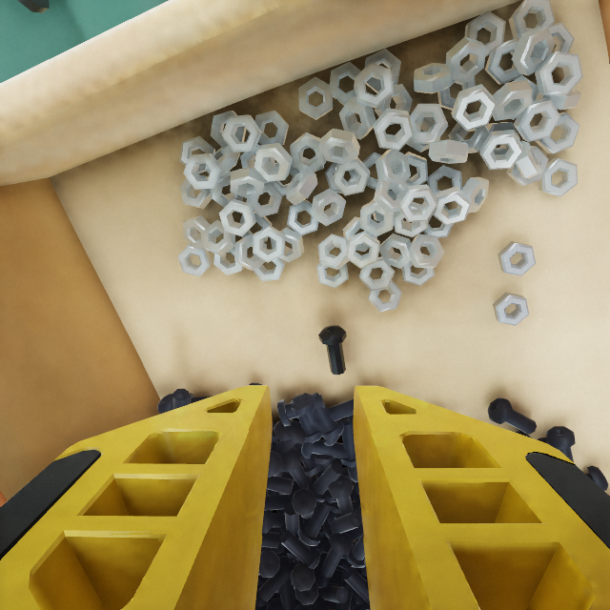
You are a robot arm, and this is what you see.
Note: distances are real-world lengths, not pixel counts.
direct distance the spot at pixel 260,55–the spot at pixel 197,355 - 7.5 cm
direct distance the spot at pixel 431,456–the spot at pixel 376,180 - 5.7 cm
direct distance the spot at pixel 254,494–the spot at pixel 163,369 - 5.5 cm
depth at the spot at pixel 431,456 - 7.1 cm
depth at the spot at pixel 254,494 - 7.6 cm
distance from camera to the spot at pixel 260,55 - 6.5 cm
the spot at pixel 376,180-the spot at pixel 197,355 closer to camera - the spot at pixel 376,180
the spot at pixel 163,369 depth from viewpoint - 12.0 cm
